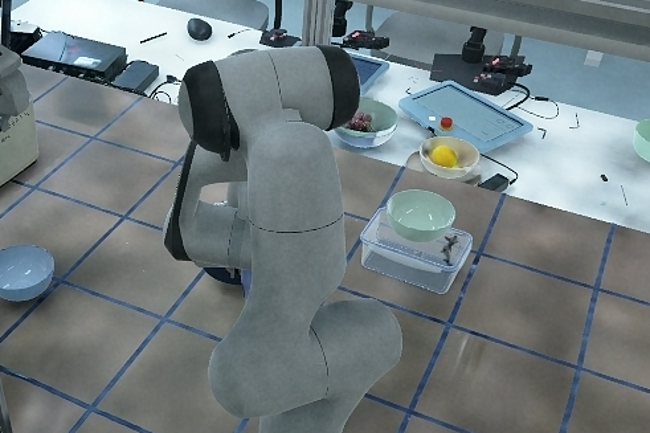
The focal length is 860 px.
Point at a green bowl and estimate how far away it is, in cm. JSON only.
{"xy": [429, 213], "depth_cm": 176.0}
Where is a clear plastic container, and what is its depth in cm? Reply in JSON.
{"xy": [368, 256], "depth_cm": 174.4}
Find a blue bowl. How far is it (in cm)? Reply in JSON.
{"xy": [17, 281], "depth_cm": 171.7}
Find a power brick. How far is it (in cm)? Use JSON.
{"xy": [131, 78], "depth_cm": 248.8}
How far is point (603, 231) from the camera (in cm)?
187.5
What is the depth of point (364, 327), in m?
1.058
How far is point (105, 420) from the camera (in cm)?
145.3
